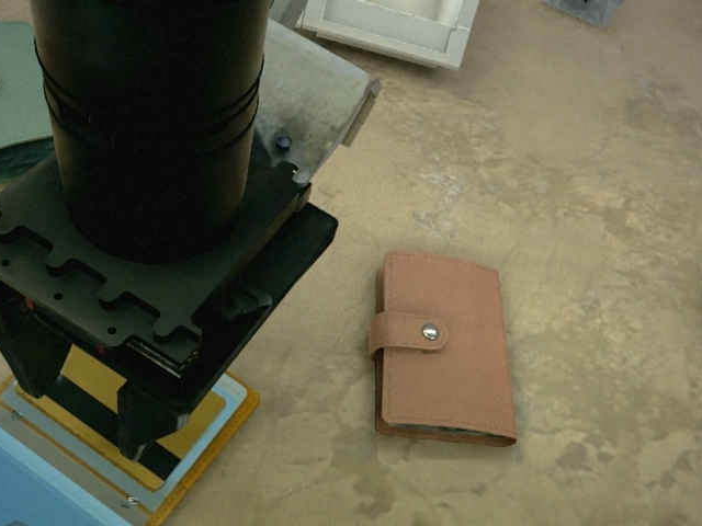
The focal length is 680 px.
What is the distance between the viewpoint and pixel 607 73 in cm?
59.6

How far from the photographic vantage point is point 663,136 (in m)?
0.566

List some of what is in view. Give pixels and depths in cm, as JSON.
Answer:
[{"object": "pink card holder", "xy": [457, 355], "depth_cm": 37.8}]

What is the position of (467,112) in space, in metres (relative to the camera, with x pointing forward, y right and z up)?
(0.526, 0.090, 0.117)

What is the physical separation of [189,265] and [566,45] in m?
0.500

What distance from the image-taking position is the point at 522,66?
1.884 ft

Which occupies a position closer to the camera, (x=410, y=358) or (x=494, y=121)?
(x=410, y=358)

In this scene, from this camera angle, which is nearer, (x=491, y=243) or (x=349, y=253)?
(x=349, y=253)

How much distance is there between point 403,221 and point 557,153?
15.5cm

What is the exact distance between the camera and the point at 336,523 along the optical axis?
33.6cm

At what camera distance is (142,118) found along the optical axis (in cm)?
16.3

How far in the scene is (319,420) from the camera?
363 mm

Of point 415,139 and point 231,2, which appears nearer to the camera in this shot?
point 231,2

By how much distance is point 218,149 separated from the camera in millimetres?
181

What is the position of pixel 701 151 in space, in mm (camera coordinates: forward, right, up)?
(566, 292, 93)

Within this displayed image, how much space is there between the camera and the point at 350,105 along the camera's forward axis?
25.7 centimetres

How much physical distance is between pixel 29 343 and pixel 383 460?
0.188 m
